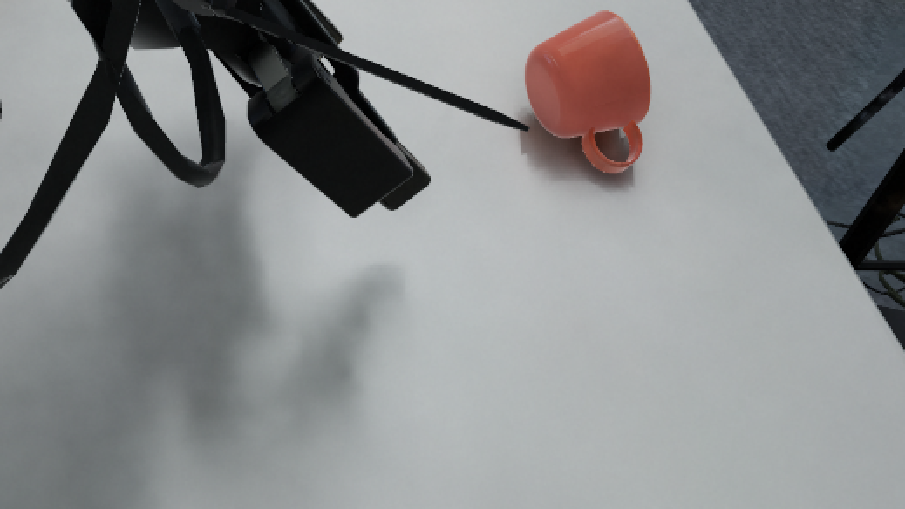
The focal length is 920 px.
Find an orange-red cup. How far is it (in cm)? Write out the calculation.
Location: (605, 86)
Edge pixels: (563, 30), (630, 165)
Size in pixels = √((630 - 563)² + (165 - 30)²) = 151 px
Actual size ≈ 7.1 cm
Distance from the camera = focal length · actual size / size in pixels = 920 · 7.1 / 151 = 43.3 cm
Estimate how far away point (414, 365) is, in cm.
35.8
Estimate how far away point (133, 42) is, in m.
0.285
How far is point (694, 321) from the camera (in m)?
0.396
